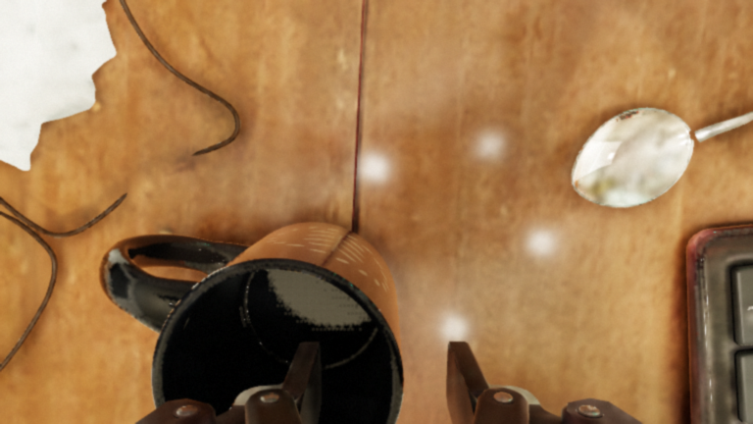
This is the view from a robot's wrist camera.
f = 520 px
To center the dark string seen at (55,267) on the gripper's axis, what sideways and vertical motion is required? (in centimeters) left 16.5 centimeters and up 1.2 centimeters
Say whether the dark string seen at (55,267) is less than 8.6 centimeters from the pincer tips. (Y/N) N
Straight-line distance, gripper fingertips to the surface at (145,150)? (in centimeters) 16.7 centimeters
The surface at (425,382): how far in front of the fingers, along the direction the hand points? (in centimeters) 9.1 centimeters
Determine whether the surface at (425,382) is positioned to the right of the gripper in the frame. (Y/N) Y
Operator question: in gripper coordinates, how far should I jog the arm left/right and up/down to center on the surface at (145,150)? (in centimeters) left 11.8 centimeters and up 7.1 centimeters
